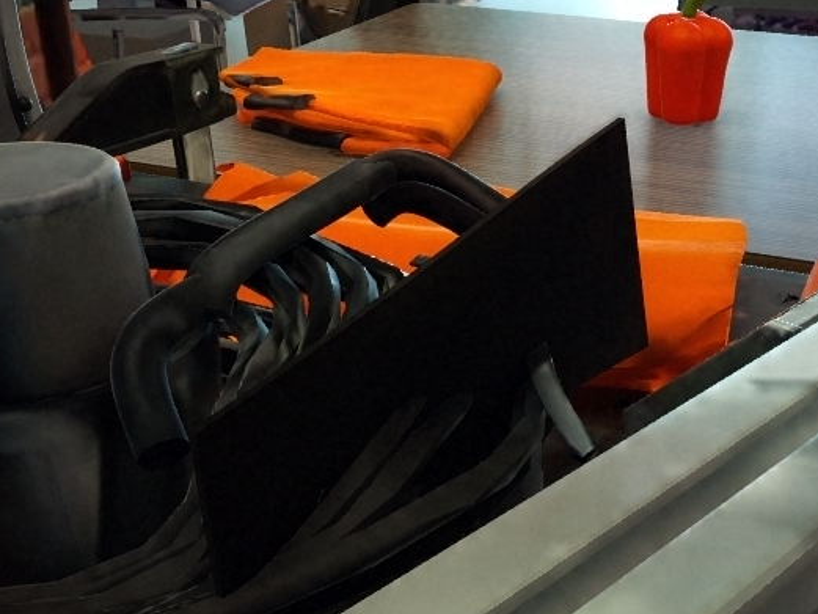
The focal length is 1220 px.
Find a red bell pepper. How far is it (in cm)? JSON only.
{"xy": [683, 46], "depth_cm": 67.1}
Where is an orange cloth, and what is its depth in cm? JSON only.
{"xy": [402, 110], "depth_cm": 65.7}
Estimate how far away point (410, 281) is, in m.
0.20
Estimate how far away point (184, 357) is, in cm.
22.2
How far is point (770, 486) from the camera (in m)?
0.18
